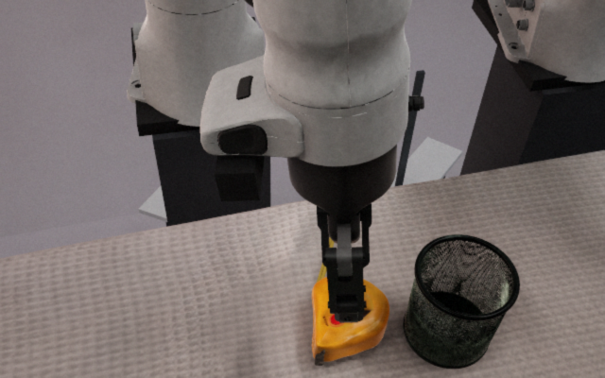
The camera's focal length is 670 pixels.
Jaw opening for the black mesh pen holder? In inches, please. 3.1 inches
Estimate the actual length of the black mesh pen holder. In inches, please. 4.7 inches
How far does the black mesh pen holder lie from the point of view of this shot? In inches, please. 21.9 inches
